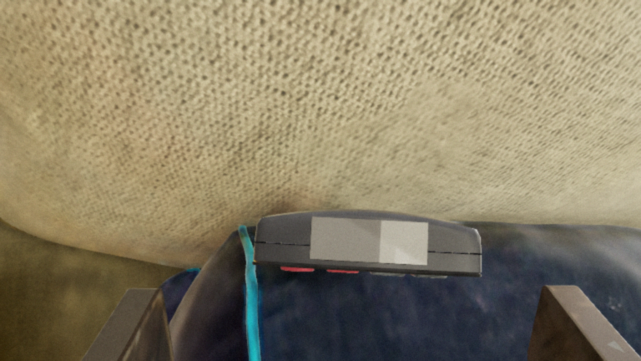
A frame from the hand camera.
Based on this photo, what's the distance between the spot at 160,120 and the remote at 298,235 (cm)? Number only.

10.1

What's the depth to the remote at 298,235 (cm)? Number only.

8.9

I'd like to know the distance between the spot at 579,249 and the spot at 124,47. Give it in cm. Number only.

24.0

